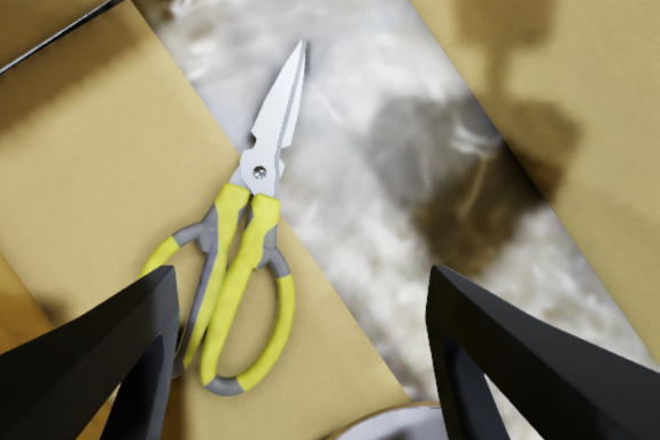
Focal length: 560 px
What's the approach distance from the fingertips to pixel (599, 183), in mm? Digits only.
171
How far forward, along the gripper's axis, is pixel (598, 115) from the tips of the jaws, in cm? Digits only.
15.8
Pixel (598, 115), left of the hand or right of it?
right
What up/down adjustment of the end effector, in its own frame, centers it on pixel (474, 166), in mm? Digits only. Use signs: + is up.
-78
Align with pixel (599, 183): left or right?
right
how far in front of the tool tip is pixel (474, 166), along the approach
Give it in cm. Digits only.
22.4
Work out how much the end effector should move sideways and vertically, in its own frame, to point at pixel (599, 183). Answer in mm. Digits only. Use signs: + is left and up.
(-163, -63)
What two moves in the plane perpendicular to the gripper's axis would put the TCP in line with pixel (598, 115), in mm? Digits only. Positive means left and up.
(-145, -19)
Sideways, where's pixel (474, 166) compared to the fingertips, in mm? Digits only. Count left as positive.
-114
